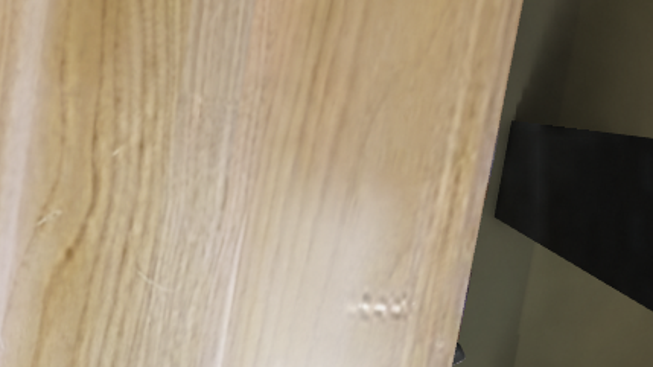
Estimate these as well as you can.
Query: Compute the depth of the spot at pixel (17, 363) in camera coordinates.
Result: 42.1 centimeters.
Query: Compute the depth of the spot at pixel (291, 78) in camera coordinates.
Result: 41.3 centimeters.
Query: Compute the depth of the spot at pixel (580, 315) in camera coordinates.
Result: 133.1 centimeters.
Query: Compute the depth of the spot at pixel (31, 247) in camera coordinates.
Result: 41.6 centimeters.
